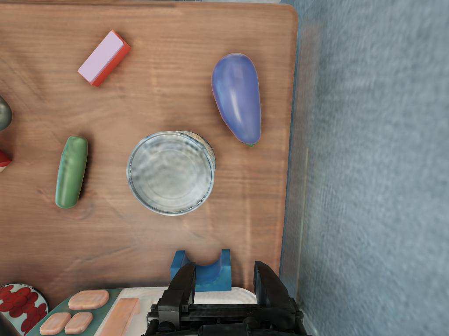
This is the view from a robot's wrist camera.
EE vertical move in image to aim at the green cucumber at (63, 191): up
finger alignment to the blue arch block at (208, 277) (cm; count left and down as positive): [+1.7, +2.5]
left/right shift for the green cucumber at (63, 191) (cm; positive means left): +15.1
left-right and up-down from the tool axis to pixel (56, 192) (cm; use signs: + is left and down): [+15.8, -6.8]
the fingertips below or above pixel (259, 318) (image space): above
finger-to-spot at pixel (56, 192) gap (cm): 17.3
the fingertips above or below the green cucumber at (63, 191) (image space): below
